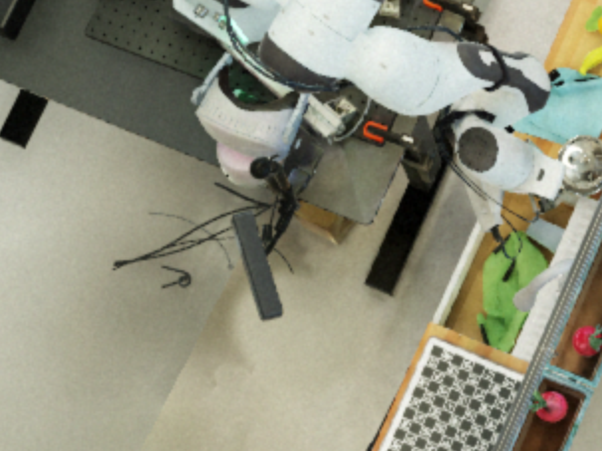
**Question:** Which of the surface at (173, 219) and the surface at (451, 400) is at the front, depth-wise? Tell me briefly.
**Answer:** the surface at (451, 400)

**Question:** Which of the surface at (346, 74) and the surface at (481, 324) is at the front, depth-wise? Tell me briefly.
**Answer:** the surface at (346, 74)

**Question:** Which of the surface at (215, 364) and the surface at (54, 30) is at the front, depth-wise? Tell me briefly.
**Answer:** the surface at (54, 30)

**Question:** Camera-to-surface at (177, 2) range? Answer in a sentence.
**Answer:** It's 2.21 m away.

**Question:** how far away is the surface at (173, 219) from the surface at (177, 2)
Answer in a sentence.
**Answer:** They're about 0.85 m apart.

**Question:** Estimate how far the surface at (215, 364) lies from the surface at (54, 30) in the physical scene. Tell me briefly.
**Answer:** Just about 0.89 m.

